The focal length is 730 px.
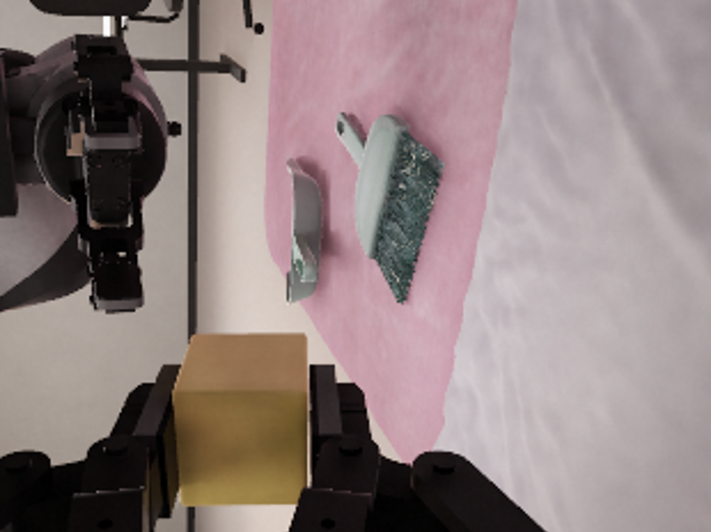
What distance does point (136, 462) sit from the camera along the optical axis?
0.461 ft

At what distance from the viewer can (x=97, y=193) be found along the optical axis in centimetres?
37.7

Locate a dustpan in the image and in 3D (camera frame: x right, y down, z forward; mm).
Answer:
(306, 260), at (-47, -4, 677)

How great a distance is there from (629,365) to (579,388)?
0.039 meters

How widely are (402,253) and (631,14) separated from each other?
0.850 ft

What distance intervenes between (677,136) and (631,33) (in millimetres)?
56

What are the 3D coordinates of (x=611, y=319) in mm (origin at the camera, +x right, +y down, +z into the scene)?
(118, 26, 349)

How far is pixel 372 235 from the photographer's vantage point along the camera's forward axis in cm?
60.0

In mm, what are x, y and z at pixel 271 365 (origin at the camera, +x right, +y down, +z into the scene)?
(-21, 25, 175)

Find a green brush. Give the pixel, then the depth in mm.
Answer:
(407, 163), 555 mm

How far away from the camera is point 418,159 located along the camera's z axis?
0.527m

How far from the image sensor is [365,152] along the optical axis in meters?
0.605

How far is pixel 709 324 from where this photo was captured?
0.297m

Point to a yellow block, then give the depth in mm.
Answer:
(244, 434), 167 mm

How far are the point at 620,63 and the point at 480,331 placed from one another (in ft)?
0.583

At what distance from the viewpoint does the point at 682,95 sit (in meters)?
0.307

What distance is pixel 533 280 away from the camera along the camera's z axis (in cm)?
40.7
